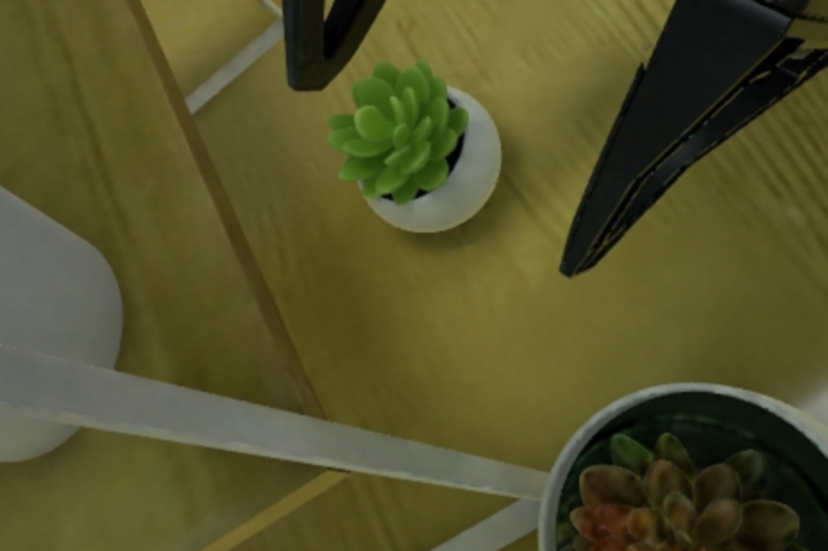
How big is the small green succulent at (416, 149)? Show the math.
Actual size ≈ 6.9 cm
Opposite edges: (354, 102), (485, 202)
Apparent size = √((485 − 354)² + (202 − 102)²) = 165 px
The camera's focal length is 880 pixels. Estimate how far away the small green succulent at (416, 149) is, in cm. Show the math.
Distance from the camera = focal length × actual size ÷ apparent size = 880 × 6.9 ÷ 165 = 36.8 cm
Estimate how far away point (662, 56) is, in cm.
17.0
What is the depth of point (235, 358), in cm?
23.2
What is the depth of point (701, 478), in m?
0.243
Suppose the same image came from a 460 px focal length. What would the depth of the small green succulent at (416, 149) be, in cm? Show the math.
Distance from the camera = focal length × actual size ÷ apparent size = 460 × 6.9 ÷ 165 = 19.2 cm
